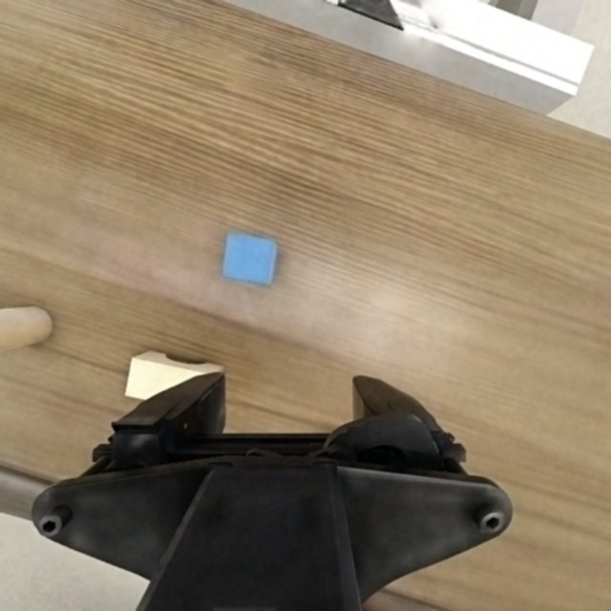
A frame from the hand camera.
Prompt: What distance separates the spot at column 598, row 533 from the tall wooden cylinder near column 11, row 329?
Response: 48.3cm

Prompt: Identify whichever of the spot at column 222, row 535 and the tall wooden cylinder near column 11, row 329 lies farther from the camera.
Response: The tall wooden cylinder near column 11, row 329

Prompt: Which sits closer to the camera, the spot at column 461, row 317 or the blue cube near column 245, row 260, in this frame?
Response: The blue cube near column 245, row 260

Prompt: Determine whether the spot at column 242, row 289 is positioned farther from the camera than the spot at column 383, row 572.
Response: Yes

